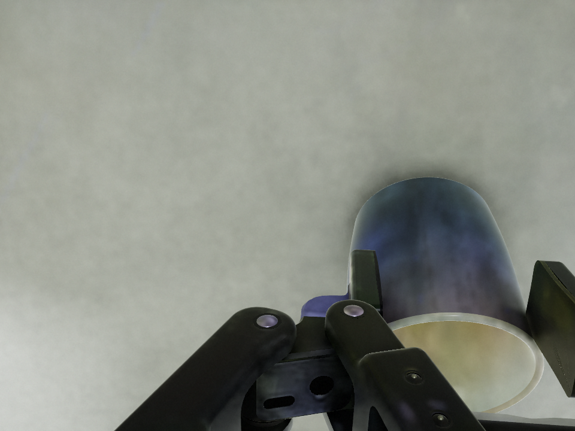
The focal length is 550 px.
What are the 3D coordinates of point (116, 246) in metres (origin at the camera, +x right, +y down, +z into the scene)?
(-0.074, 0.013, 0.246)

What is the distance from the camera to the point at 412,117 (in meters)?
0.214

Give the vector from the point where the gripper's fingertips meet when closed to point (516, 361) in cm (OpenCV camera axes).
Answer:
(2.7, 2.9, 1.5)

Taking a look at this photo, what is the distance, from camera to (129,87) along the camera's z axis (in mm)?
221

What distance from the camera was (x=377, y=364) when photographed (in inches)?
3.64

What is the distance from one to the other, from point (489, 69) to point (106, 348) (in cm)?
20.8

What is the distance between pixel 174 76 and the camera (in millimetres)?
218

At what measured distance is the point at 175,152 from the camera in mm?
228

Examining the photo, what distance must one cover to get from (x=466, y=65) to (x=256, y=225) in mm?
106

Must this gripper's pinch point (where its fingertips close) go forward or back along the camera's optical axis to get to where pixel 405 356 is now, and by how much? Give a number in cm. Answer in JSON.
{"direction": "back", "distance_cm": 7.0}

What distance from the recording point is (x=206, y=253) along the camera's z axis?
0.243m

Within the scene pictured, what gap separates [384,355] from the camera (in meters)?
0.095

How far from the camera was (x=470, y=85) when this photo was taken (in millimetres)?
208

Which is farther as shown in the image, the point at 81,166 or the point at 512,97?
the point at 81,166

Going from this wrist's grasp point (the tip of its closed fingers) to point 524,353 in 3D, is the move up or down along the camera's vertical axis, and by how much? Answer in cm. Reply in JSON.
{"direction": "down", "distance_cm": 2.5}

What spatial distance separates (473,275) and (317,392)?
0.226 feet

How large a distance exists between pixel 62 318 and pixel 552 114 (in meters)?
0.229

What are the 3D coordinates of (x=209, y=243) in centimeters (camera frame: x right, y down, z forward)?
(-3.3, 1.2, 24.1)

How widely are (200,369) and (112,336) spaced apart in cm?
17.9

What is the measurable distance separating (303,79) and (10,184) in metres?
0.132

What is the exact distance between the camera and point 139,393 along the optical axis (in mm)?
272

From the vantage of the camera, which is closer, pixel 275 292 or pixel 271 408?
pixel 271 408

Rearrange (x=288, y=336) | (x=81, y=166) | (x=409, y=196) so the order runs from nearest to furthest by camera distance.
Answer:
(x=288, y=336)
(x=409, y=196)
(x=81, y=166)

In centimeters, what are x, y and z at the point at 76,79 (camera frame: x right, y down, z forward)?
(-8.2, -5.3, 22.2)

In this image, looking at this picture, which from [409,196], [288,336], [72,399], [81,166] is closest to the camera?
[288,336]

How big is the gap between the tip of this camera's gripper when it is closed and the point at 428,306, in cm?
1.6
